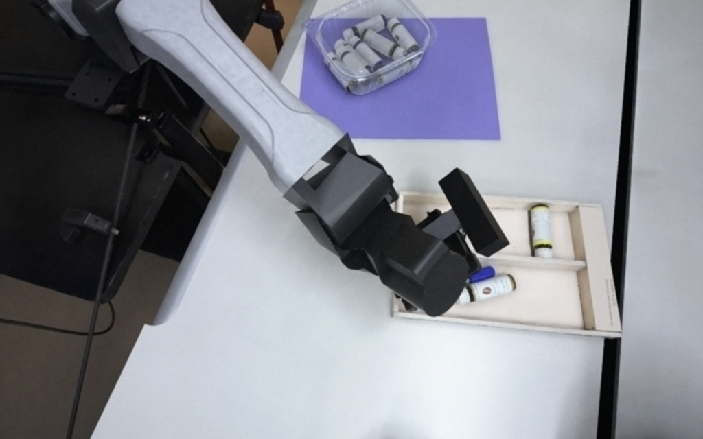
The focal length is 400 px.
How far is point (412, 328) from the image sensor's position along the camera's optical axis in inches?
21.17

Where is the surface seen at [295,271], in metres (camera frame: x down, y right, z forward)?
(0.074, -0.080, 0.572)

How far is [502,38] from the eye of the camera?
28.17 inches

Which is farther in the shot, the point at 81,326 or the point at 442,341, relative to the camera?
the point at 81,326

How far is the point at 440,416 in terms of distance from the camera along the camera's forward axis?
0.498 m

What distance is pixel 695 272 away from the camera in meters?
0.553

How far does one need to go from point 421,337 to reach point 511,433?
0.152 metres

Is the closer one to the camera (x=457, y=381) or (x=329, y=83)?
(x=457, y=381)

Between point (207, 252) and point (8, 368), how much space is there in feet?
3.720

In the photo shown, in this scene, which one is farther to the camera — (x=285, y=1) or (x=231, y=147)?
(x=285, y=1)

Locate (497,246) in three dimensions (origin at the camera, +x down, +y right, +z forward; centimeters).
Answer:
(2.6, 13.7, 37.7)

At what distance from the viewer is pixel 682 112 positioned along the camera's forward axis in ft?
2.124

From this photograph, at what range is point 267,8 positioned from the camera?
0.768 meters

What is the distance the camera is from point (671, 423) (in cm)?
48.8

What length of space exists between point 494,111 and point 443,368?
0.412 m

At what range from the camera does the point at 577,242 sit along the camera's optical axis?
0.560 metres

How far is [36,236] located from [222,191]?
263mm
